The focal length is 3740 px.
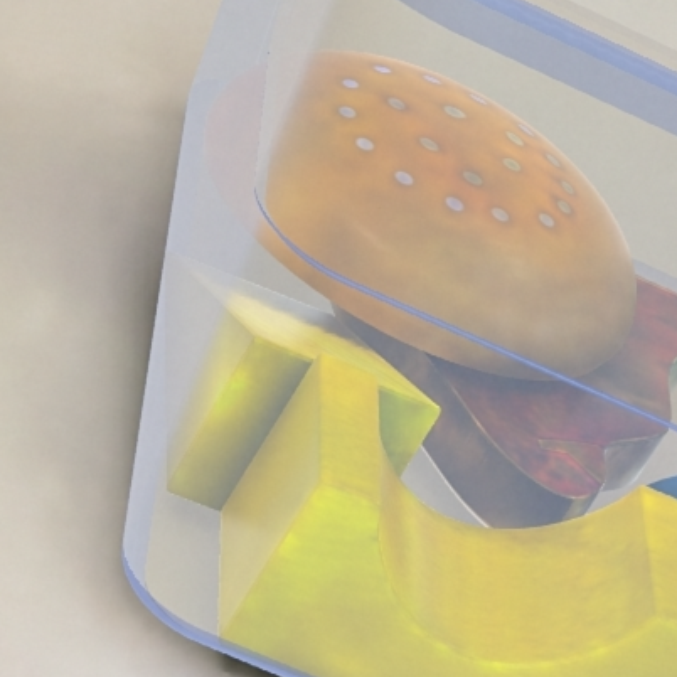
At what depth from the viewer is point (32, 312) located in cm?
54.4

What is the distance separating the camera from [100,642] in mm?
488

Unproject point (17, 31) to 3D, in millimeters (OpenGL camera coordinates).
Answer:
(-52, 50, -610)

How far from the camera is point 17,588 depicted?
48.9cm

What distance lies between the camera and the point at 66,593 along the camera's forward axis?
1.617 ft

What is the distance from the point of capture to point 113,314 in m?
0.554

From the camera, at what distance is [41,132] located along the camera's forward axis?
58.7 cm

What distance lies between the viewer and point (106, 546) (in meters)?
0.506

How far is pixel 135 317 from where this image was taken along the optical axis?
556 mm

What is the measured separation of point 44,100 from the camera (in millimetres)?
596
